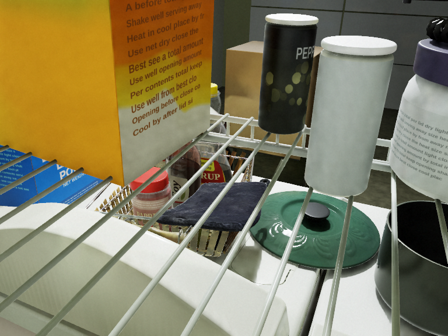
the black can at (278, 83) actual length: 9.3 cm
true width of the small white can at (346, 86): 4.0 cm
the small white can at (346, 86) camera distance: 21.9 cm
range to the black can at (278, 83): 31.3 cm
